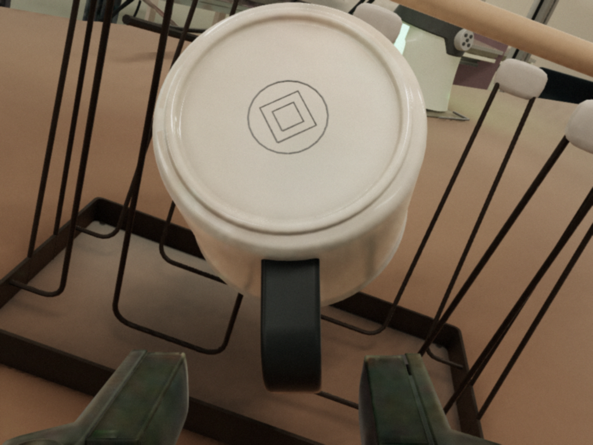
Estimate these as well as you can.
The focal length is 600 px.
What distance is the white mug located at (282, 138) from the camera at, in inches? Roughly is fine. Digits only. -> 7
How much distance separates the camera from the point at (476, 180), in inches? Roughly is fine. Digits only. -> 27
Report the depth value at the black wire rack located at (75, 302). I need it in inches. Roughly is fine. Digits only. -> 11
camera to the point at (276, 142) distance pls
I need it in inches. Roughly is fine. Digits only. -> 7
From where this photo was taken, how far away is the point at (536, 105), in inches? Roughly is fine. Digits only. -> 56
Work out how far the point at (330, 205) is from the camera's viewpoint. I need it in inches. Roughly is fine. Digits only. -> 7
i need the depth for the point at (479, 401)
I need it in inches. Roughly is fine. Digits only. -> 13
